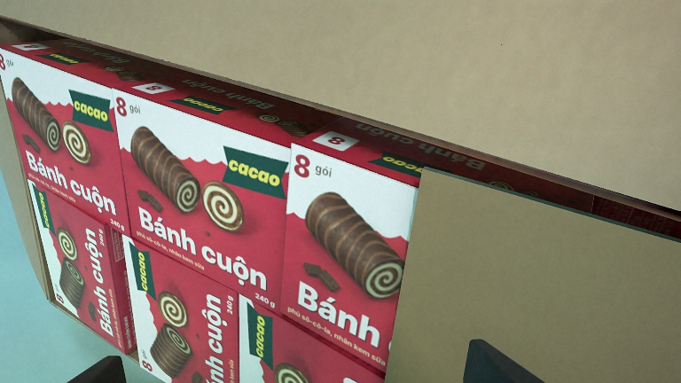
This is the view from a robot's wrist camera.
Q: What's the range from the camera to the snack box seen at (185, 319)? Report lengths in inches.
A: approx. 11.9 in
Q: How much distance separates the camera from point (410, 42)? Report lengths in inches.
A: approx. 6.9 in
Q: Can you tell how far point (569, 267) is from the camera? Report lengths in inches.
A: approx. 6.2 in
